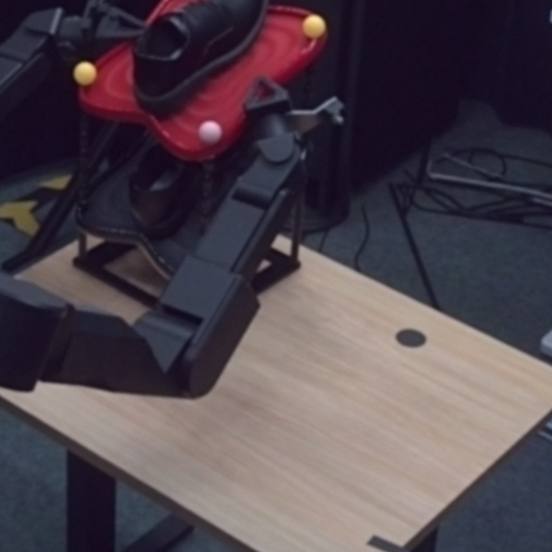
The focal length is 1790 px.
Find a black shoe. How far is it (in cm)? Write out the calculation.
Pixel: (188, 44)
Edge pixels: (171, 11), (219, 68)
Span in pixels = √((219 - 171)² + (68 - 11)²) = 75 px
Real span ≈ 11.3 cm
Distance from the camera = focal length · real span / span in pixels = 1790 · 11.3 / 75 = 269.7 cm
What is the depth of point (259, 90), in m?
2.583
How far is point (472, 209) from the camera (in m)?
4.326
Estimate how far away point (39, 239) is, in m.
3.994
